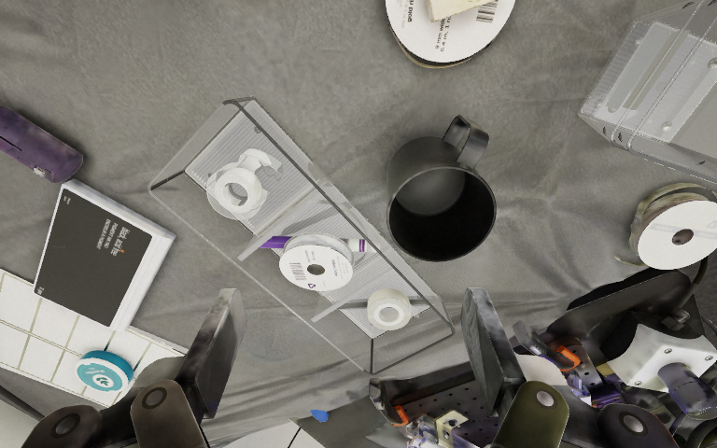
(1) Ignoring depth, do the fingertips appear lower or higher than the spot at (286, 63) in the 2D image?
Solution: Lower.
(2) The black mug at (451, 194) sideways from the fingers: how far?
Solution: Right by 4 inches.
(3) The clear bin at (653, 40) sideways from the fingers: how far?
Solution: Right by 8 inches.
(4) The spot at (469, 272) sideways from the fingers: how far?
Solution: Right by 5 inches.
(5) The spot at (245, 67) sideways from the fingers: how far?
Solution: Left by 4 inches.
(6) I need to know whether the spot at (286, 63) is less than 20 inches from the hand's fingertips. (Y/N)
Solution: Y.
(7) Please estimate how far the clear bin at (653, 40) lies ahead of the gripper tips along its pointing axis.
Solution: 6 inches.
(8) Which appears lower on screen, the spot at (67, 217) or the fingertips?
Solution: The fingertips.
